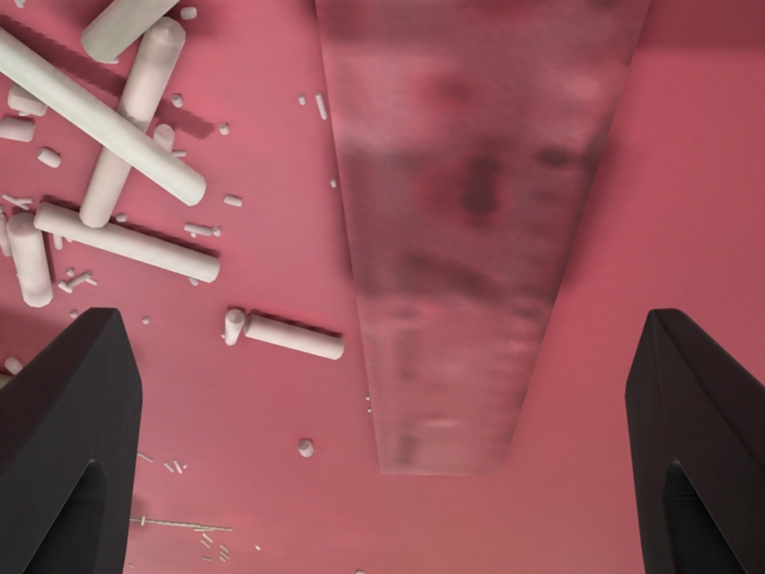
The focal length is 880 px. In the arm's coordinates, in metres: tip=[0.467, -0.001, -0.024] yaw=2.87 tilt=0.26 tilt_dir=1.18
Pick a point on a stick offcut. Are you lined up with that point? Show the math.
Stick offcut: at (33, 269)
Where the gripper would land: (394, 51)
Offset right in the picture: about -0.065 m
Offset up in the picture: about -0.053 m
Picture right, in the arm's axes = (cos(yaw), sin(yaw)) = (cos(2.87), sin(2.87)) = (-0.963, 0.268)
Picture up, in the arm's axes = (-sin(yaw), cos(yaw)) = (-0.268, -0.963)
Move = offset right * picture right + offset up * picture up = -0.065 * (-0.963, 0.268) + (-0.053) * (-0.268, -0.963) = (0.077, 0.034) m
Target = tip + move = (0.467, -0.001) + (0.077, 0.034) = (0.544, 0.033) m
Length of the move = sqrt(0.077^2 + 0.034^2) = 0.084 m
Lined up (within 0.02 m)? 0.084 >= 0.02, so no
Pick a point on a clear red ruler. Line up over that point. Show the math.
Clear red ruler: at (450, 340)
Where the gripper would land: (394, 51)
Offset right in the picture: about 0.013 m
Offset up in the picture: about -0.084 m
Picture right, in the arm's axes = (cos(yaw), sin(yaw)) = (cos(2.87), sin(2.87)) = (-0.963, 0.268)
Picture up, in the arm's axes = (-sin(yaw), cos(yaw)) = (-0.268, -0.963)
Move = offset right * picture right + offset up * picture up = 0.013 * (-0.963, 0.268) + (-0.084) * (-0.268, -0.963) = (0.010, 0.084) m
Target = tip + move = (0.467, -0.001) + (0.010, 0.084) = (0.477, 0.083) m
Length of the move = sqrt(0.010^2 + 0.084^2) = 0.085 m
Lined up before moving (within 0.02 m)? 0.085 >= 0.02, so no
